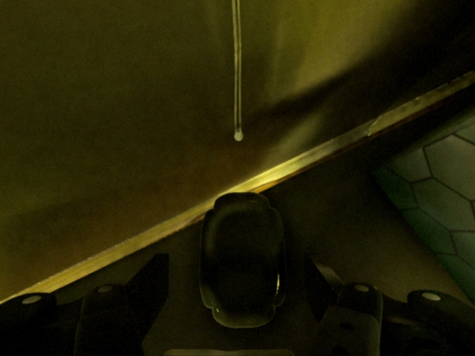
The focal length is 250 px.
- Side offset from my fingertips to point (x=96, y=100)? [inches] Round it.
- The left/right gap between the gripper fingers and point (x=96, y=100) measures 4 inches left.
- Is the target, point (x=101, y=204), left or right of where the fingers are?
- With respect to the fingers, point (x=101, y=204) is located on the left.
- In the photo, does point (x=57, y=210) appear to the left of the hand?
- yep
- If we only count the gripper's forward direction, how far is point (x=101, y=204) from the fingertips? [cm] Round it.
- Along where the gripper points, the separation between its tips and point (x=101, y=204) is 24 centimeters.
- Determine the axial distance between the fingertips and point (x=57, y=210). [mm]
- The approach depth from the fingertips to point (x=57, y=210) is about 184 millimeters.
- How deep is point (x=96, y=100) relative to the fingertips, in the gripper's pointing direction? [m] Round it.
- In the gripper's forward direction, the gap from the tips to point (x=96, y=100) measures 0.05 meters.
